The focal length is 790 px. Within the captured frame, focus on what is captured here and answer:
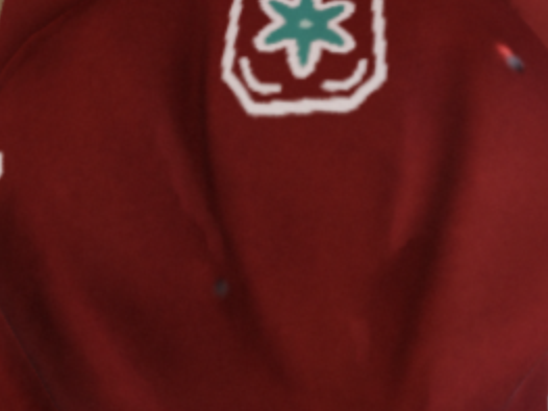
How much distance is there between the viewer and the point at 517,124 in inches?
7.03

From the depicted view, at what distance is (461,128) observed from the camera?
17.8 cm

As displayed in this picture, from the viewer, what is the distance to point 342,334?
176 millimetres

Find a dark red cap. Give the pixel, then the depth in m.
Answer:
(176,366), 0.179 m

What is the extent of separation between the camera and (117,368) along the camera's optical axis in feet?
0.550

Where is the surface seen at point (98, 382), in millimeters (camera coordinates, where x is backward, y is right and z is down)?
(-162, -37, 37)

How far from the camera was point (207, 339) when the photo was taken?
0.184 m

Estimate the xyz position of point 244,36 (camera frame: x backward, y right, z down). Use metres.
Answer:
(-0.195, -0.008, -0.042)

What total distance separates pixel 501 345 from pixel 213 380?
6.2 cm

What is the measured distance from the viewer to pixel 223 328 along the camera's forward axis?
0.185 meters

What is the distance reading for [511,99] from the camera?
18.0 cm

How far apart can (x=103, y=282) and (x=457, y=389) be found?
83 mm

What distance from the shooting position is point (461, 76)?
18.4 cm
